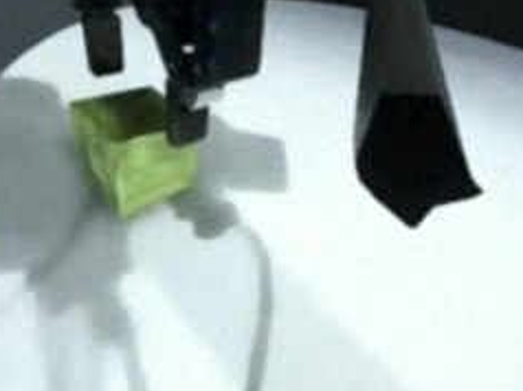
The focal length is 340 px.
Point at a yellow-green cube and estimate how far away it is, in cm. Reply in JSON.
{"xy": [137, 143], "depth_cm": 18.7}
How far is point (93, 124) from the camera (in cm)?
18.7
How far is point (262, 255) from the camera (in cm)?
20.4
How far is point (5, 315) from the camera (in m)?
0.15
